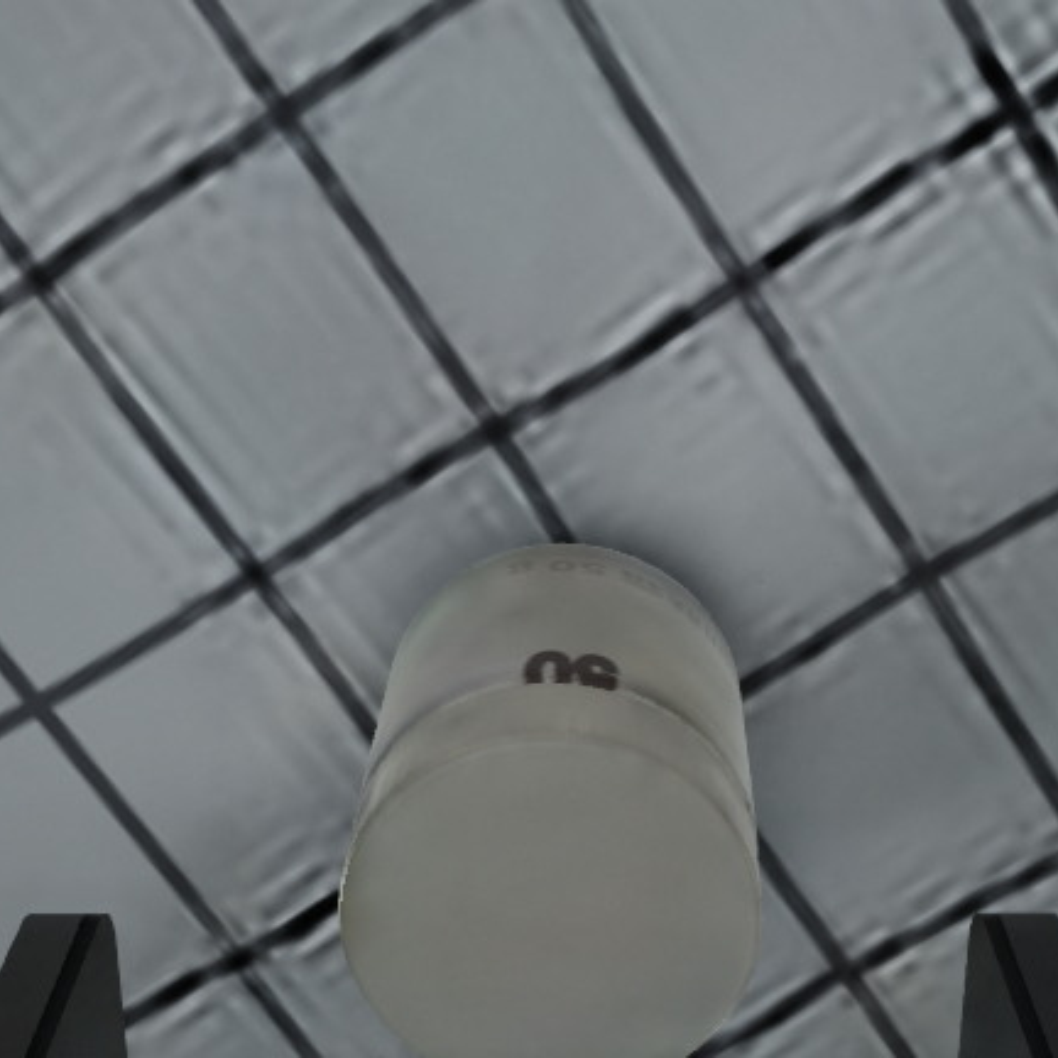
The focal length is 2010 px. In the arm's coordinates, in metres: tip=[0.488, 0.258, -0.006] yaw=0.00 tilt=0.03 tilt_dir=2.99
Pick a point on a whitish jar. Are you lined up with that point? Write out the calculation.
Whitish jar: at (564, 608)
Where the gripper would land: (555, 795)
Offset right in the picture ~ 0.000 m
Offset up in the picture ~ 0.007 m
Picture right, in the arm's axes = (cos(yaw), sin(yaw)) = (cos(0.00), sin(0.00)) = (1.000, 0.000)
Picture up, in the arm's axes = (-sin(yaw), cos(yaw)) = (0.000, 1.000)
Move = offset right * picture right + offset up * picture up = 0.000 * (1.000, 0.000) + 0.007 * (0.000, 1.000) = (0.000, 0.007) m
New position = tip + move = (0.488, 0.258) + (0.000, 0.007) = (0.488, 0.265) m
Length of the move = sqrt(0.000**2 + 0.007**2) = 0.007 m
Lined up (within 0.02 m)? 0.007 < 0.02, so yes
